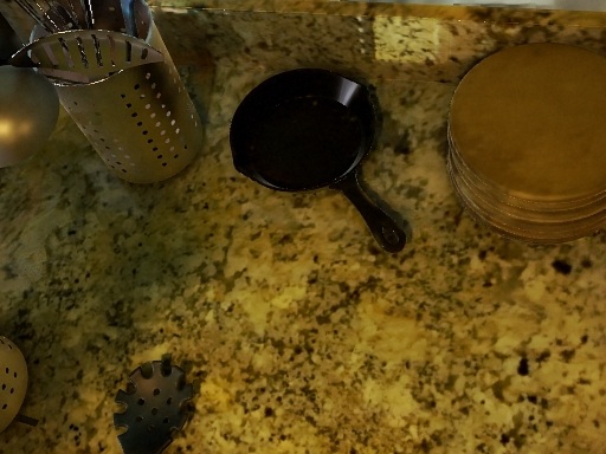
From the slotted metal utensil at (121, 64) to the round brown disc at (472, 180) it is 33.3cm.
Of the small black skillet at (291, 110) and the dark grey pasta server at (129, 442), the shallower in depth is the dark grey pasta server.
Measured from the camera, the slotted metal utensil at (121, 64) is 62.0cm away.
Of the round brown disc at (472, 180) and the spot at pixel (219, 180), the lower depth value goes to the round brown disc at (472, 180).
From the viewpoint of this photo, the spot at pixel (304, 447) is 64.1cm away.
